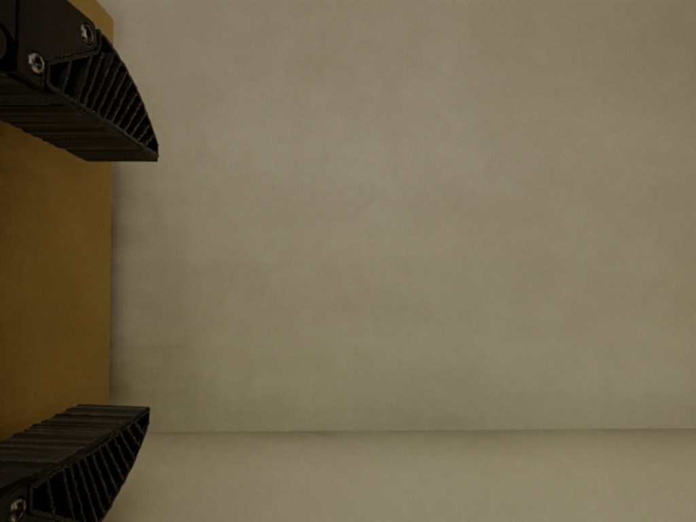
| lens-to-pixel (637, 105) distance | 279 mm |
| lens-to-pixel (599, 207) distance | 278 mm |
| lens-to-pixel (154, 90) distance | 267 mm |
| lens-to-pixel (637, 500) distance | 190 mm |
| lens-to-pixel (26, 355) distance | 177 mm |
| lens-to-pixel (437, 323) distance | 273 mm |
